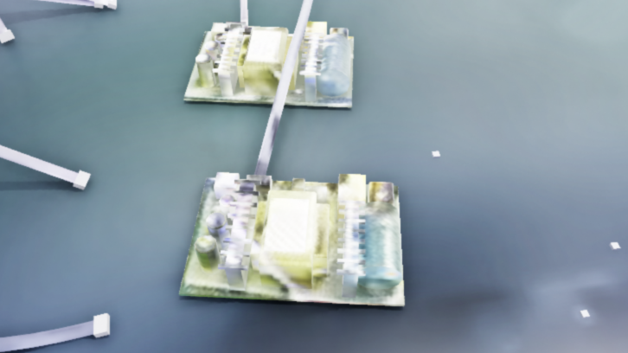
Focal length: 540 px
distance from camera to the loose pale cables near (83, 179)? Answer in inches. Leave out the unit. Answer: 11.7
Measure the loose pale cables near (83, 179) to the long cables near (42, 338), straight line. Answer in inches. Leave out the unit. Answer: 3.6
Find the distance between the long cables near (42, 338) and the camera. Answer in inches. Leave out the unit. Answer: 9.4
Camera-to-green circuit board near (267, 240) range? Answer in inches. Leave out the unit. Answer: 9.5
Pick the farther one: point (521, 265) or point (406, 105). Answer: point (406, 105)
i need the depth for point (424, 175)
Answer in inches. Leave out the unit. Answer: 11.9
